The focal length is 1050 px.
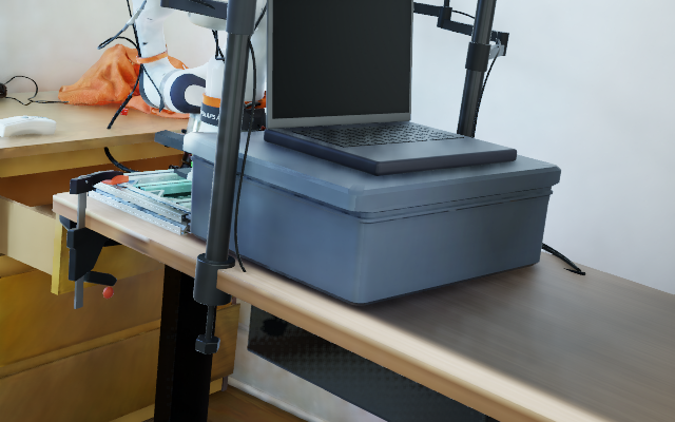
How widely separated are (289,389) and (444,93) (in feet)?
3.04

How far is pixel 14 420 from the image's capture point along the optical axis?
90.02 inches

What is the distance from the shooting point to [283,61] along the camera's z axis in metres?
1.69

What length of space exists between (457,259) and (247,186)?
34.2 cm

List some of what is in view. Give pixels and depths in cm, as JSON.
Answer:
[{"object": "storage tub", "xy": [311, 225], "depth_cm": 152.8}, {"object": "laptop computer", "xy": [335, 60], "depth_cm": 177.1}, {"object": "white controller", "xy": [19, 123], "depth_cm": 218.3}]

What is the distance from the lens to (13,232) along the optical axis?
6.989ft

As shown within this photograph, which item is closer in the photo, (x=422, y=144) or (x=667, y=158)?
(x=422, y=144)

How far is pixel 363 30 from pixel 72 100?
1046 millimetres

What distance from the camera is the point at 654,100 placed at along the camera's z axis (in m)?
2.15

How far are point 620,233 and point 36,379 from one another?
130.4 centimetres

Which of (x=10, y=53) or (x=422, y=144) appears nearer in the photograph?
(x=422, y=144)

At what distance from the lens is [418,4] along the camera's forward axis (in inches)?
91.12

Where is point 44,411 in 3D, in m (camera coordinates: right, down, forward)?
(-0.654, 0.449, 2.354)

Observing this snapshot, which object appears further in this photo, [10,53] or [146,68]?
[10,53]

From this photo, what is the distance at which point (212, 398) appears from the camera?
2855mm

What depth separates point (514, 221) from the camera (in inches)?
67.48

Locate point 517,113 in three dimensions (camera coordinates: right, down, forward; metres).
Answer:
(0.400, -0.217, 2.343)

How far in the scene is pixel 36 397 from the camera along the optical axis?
2.32 meters
